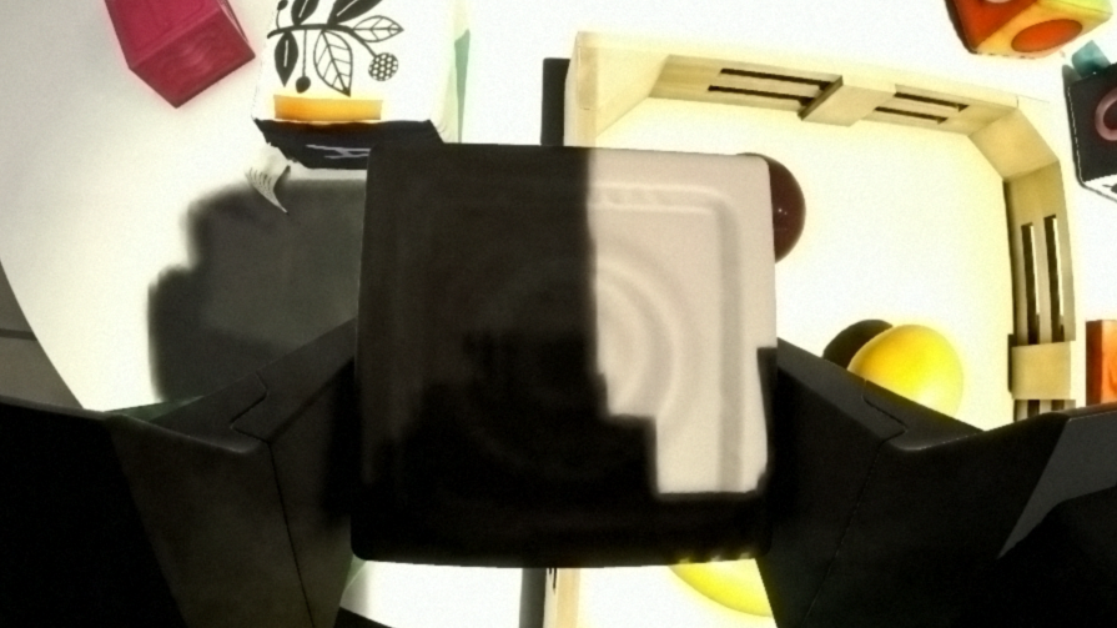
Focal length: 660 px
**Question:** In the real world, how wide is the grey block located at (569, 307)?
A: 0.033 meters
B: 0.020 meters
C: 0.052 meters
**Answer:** C

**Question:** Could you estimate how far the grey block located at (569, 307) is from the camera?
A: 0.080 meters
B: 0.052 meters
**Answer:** A

